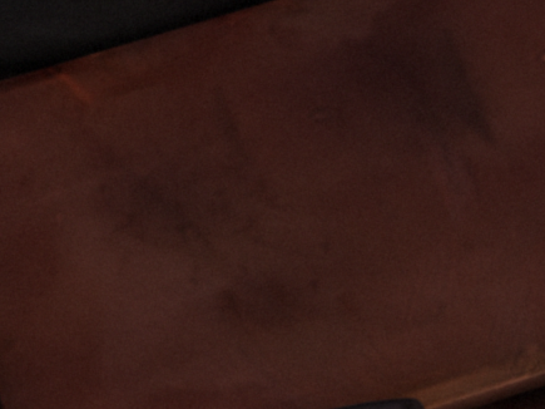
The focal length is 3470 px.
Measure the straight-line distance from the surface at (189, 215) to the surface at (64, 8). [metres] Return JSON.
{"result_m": 0.14}

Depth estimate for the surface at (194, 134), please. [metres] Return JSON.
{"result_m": 2.01}

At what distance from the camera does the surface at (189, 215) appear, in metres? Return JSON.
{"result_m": 1.99}

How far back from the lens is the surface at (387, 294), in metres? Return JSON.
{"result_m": 1.97}

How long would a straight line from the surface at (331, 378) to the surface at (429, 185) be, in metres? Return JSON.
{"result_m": 0.13}

